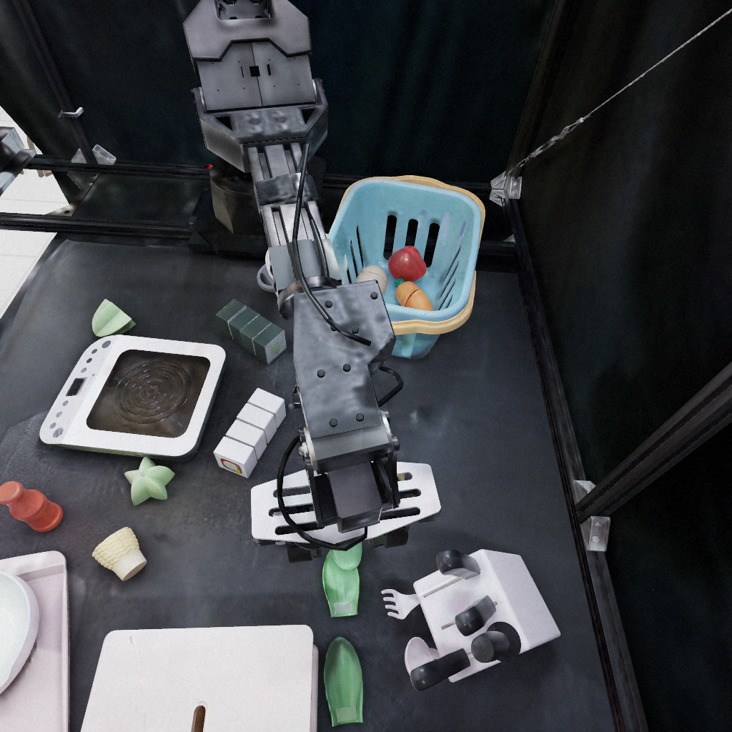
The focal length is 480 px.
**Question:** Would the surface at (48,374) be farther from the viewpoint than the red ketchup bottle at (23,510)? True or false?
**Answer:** True

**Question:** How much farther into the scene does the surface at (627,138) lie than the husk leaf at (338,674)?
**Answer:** I'd say 7.1 cm.

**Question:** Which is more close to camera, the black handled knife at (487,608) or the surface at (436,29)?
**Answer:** Going with the black handled knife at (487,608).

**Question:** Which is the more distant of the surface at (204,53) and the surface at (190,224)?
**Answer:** My answer is the surface at (190,224).

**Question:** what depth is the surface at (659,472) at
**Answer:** That's 39.5 cm.

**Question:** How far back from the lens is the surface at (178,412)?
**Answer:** It's about 54.0 cm away.

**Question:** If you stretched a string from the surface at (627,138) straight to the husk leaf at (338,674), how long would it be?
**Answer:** They're about 59.4 cm apart.

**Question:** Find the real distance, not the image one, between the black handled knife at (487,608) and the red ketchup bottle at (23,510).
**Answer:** Around 42.6 cm.

